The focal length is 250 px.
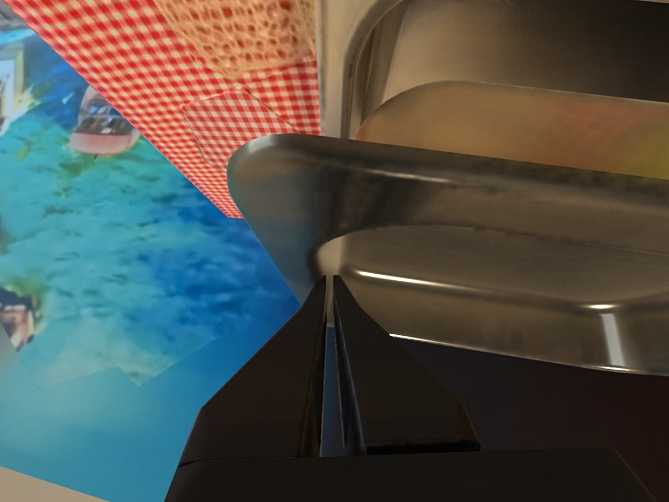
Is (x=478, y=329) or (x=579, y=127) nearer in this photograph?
(x=579, y=127)

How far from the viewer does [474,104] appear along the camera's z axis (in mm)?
67

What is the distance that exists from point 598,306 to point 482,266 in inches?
6.21

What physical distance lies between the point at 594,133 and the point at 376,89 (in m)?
0.148

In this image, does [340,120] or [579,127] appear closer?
[579,127]

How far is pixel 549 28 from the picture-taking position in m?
0.133

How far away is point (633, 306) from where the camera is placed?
0.770 feet

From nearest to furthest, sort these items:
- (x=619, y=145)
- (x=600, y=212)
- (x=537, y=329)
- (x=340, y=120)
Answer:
(x=600, y=212) < (x=619, y=145) < (x=340, y=120) < (x=537, y=329)

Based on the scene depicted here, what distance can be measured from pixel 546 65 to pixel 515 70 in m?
0.016

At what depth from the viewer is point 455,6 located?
0.131 meters

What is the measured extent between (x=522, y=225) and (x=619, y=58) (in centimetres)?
19.2

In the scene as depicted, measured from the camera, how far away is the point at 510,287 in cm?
25.4

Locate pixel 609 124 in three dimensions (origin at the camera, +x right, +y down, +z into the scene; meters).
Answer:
(0.072, -0.033, 0.065)

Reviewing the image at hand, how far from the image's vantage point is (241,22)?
18.1 cm

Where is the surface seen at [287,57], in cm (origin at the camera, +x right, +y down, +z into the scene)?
(-3.7, -15.5, 19.9)

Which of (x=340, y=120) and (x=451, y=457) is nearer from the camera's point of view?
(x=451, y=457)

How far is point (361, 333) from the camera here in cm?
6.6

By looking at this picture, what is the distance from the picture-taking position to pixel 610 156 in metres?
0.059

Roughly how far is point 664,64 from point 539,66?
0.063 metres

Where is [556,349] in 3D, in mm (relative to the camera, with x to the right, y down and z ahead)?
(230, 102, 257)

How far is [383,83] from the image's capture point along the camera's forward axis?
174 millimetres

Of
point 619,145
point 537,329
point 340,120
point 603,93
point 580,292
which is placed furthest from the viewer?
point 537,329

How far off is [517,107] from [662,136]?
1.41 inches
